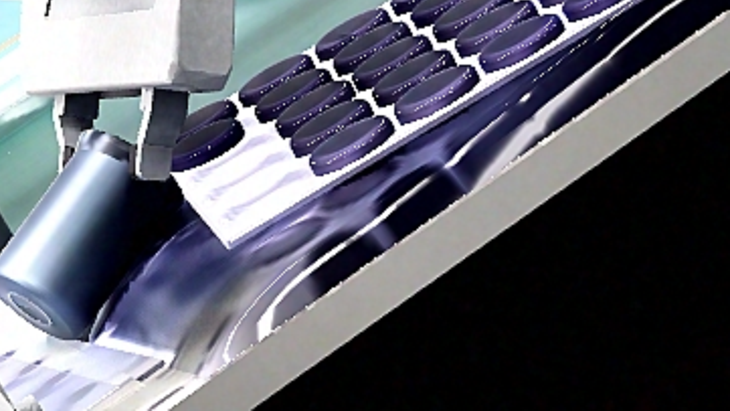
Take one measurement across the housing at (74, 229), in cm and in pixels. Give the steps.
Actual size ≈ 5.8 cm
Edge pixels: (38, 204), (129, 269)
Size in the image = sqrt((129 - 38)^2 + (269 - 204)^2) = 112 px
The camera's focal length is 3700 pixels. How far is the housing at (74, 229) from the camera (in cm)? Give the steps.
Distance = focal length * actual size / size in the image = 3700 * 5.8 / 112 = 191.6 cm
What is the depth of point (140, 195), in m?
1.935
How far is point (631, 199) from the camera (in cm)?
330.6
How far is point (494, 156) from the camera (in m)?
1.821
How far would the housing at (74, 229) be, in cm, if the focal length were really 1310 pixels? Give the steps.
Distance = focal length * actual size / size in the image = 1310 * 5.8 / 112 = 67.8 cm
